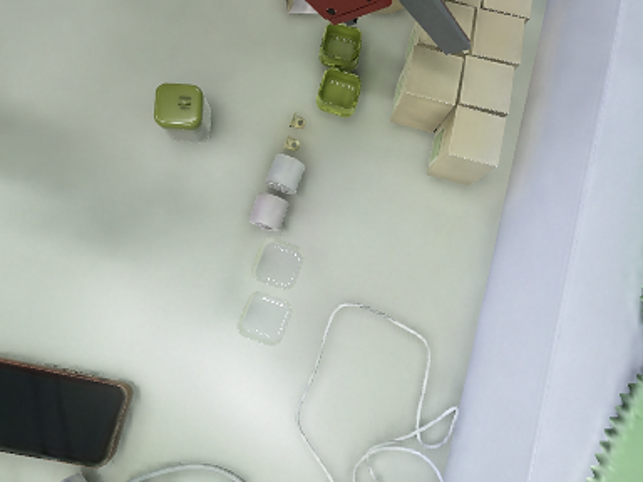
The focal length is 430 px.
[request] Could you tell me how far apart the clear jar at pixel [268, 318] and the surface at [183, 446] really are? Reply in plain English.
[reply] About 138 millimetres, straight-line.
[request] Could you tell me how far apart the cream box at pixel [419, 104] and the black phone at pixel [0, 397] really are? Reply in plain English.
[reply] About 458 millimetres, straight-line.
[request] Could you tell me how far apart the surface at [94, 29] and the surface at [457, 469] really are? Reply in plain English.
[reply] About 561 millimetres, straight-line.
[request] Could you tell me how far apart the surface at [109, 290] and the surface at [481, 270] really are? Reply in plain English.
[reply] About 371 millimetres, straight-line.
